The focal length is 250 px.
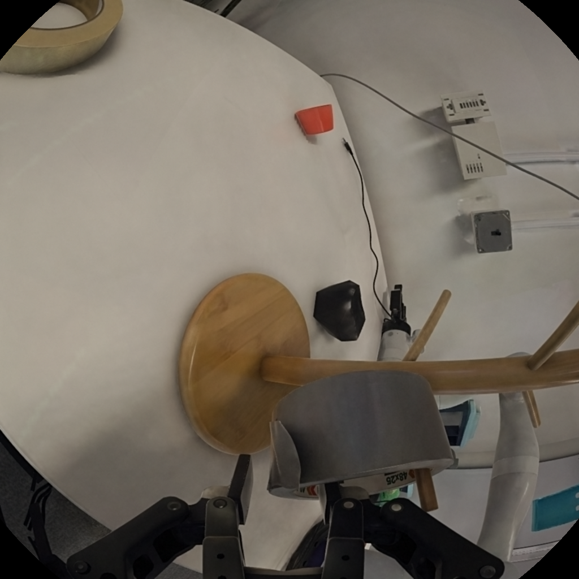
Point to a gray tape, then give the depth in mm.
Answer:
(364, 446), 84 mm

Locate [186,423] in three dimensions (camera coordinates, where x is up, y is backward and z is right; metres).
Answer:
(-0.096, -0.154, -0.074)

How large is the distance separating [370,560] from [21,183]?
0.55 metres

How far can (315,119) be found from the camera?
0.31 m

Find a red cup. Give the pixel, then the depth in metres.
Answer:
(310,117), 0.313 metres

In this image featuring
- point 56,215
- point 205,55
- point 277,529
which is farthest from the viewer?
point 277,529

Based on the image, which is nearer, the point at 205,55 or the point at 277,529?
the point at 205,55

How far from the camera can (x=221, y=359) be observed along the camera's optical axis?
17.3 cm

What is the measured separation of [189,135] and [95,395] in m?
0.20

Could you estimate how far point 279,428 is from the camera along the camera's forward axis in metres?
0.10

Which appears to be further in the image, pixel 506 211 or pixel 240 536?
pixel 506 211

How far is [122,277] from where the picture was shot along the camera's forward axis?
0.13m

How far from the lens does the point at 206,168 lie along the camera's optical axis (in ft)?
0.62

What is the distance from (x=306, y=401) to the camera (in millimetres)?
113

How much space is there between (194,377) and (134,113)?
0.19 m

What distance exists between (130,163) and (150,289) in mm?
87

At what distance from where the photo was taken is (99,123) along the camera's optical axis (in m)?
0.11

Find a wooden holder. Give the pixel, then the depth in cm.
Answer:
[229,381], 17.6 cm

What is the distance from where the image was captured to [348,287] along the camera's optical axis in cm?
31.5

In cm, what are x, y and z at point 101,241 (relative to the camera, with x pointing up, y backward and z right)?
(2.8, -11.8, -10.9)
